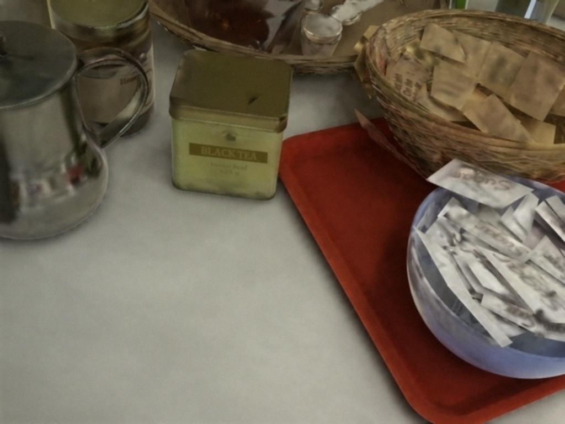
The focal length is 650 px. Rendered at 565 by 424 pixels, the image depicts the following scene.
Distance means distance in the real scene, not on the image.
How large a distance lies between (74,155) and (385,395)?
0.874ft

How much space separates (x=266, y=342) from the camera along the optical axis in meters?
0.440

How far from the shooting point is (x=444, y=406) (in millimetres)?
418

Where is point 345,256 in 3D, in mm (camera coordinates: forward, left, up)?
(490, -48, -34)

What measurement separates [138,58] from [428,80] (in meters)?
0.270

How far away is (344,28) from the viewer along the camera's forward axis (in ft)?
2.273

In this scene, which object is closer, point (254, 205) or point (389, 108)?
point (389, 108)

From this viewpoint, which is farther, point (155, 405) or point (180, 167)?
point (180, 167)

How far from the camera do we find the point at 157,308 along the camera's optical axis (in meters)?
0.448

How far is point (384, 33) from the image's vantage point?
21.79 inches

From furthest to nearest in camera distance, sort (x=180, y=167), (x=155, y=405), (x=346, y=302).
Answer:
(x=180, y=167), (x=346, y=302), (x=155, y=405)

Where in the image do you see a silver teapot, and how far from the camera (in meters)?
(64, 169), 0.445 meters

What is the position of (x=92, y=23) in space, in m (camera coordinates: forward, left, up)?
(0.472, 0.138, 0.137)

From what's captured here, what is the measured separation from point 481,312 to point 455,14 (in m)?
0.338

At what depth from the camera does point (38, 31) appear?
432 millimetres

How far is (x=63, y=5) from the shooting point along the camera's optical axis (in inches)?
18.98

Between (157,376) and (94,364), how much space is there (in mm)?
42

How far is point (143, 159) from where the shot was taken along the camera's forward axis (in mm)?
540

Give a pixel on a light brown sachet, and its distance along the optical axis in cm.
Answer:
[539,72], 56.2 cm

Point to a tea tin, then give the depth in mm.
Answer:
(202, 160), 494 mm
